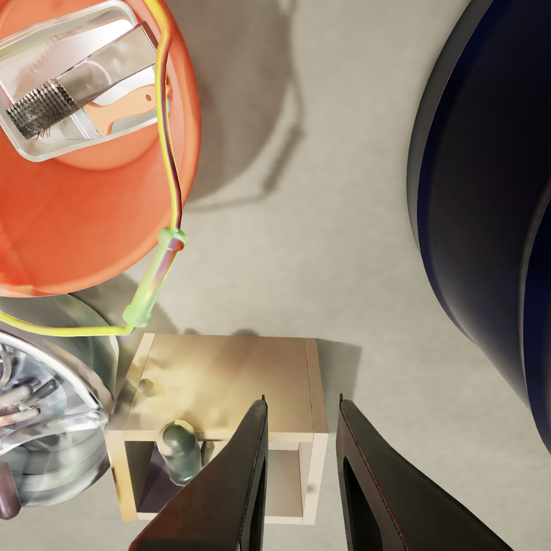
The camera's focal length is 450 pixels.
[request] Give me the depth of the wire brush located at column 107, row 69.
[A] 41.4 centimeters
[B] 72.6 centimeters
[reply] [A]
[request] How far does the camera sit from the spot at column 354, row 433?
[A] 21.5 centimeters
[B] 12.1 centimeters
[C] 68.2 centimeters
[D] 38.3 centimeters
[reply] [B]
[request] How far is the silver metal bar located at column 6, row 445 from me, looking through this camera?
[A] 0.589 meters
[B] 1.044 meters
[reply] [A]
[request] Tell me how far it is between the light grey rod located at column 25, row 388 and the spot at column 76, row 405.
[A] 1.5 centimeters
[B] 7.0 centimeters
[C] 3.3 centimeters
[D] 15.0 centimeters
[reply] [B]
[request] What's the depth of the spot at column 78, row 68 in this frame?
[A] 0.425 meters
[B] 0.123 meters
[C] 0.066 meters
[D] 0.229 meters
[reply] [A]
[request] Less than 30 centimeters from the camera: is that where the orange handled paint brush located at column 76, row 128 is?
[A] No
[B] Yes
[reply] [A]
